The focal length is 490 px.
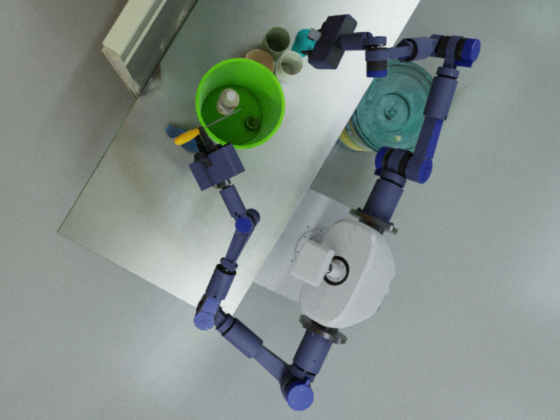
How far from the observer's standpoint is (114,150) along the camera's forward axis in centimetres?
181.7

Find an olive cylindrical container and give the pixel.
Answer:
(276, 36)

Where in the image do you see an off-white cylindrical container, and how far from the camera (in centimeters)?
[292, 65], 188.4 centimeters

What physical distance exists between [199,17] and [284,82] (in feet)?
1.302

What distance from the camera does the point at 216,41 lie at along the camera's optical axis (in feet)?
6.095

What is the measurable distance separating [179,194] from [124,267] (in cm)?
34.3

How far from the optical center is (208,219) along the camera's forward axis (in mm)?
1899

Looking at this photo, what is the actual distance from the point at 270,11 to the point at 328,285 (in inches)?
42.75

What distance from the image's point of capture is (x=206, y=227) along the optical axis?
1.900 metres

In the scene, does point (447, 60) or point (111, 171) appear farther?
point (111, 171)

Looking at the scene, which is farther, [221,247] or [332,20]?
[221,247]

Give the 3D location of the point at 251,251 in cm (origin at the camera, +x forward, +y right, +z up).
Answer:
(194.0, -11.1, -16.6)

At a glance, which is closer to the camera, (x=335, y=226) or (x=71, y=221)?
(x=335, y=226)

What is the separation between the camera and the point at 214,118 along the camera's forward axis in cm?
187.0

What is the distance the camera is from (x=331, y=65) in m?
1.355

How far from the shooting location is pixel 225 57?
6.129 feet

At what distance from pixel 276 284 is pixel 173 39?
1251mm

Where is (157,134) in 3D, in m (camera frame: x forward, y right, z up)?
(1.842, -0.459, 0.283)

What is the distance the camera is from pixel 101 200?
5.975 ft
